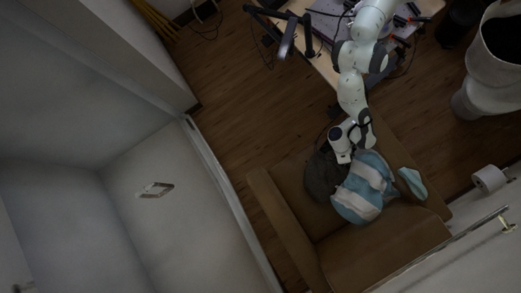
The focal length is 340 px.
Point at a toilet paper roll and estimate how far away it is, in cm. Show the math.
Location: (487, 176)
Edges: (476, 186), (501, 171)
Size in the image = √((501 − 476)² + (186 − 171)²) = 29 px
Actual size ≈ 14.7 cm
Distance = focal length × actual size / size in the image = 340 × 14.7 / 29 = 172.3 cm
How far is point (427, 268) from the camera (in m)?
1.28
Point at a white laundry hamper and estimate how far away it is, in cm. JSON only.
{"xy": [492, 74], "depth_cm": 176.4}
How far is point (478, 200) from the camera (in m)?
1.78
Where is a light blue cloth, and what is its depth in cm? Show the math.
Location: (410, 176)
Edges: (404, 166), (426, 197)
Size in the image = √((426 − 404)² + (197 − 166)²) = 38 px
Actual size ≈ 17.1 cm
Distance = focal length × actual size / size in the image = 340 × 17.1 / 38 = 153.0 cm
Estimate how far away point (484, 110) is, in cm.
187.9
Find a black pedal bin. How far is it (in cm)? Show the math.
Location: (451, 23)
Edges: (445, 12), (469, 32)
Size in the image = √((469 − 445)² + (32 − 12)²) = 31 px
Actual size ≈ 20.3 cm
Distance = focal length × actual size / size in the image = 340 × 20.3 / 31 = 222.6 cm
